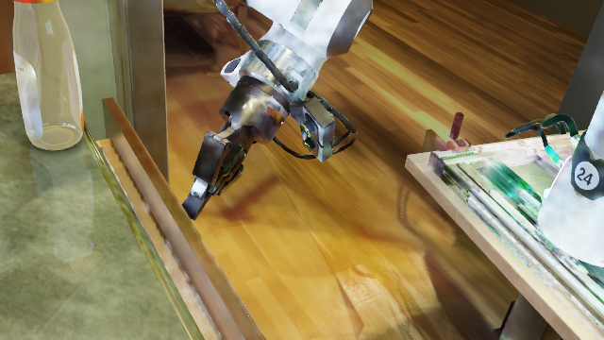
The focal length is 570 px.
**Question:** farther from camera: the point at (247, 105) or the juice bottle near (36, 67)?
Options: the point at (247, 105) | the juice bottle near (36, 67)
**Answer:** the point at (247, 105)

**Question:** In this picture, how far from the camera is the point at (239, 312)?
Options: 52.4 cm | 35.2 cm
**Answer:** 52.4 cm

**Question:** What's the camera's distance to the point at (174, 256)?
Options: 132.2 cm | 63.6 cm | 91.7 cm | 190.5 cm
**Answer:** 63.6 cm

